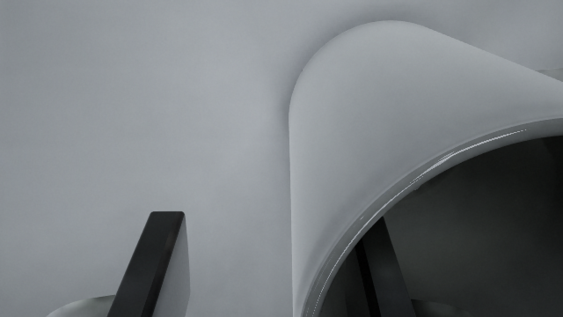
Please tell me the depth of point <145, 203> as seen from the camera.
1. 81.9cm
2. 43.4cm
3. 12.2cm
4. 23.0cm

4. 23.0cm

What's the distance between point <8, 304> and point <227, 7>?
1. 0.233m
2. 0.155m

2. 0.155m

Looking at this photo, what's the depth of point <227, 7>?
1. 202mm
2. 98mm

1. 202mm

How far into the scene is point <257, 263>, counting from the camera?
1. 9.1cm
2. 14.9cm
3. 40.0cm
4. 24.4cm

4. 24.4cm

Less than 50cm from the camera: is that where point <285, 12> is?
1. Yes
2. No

1. Yes

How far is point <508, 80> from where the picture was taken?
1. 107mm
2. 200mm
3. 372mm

1. 107mm

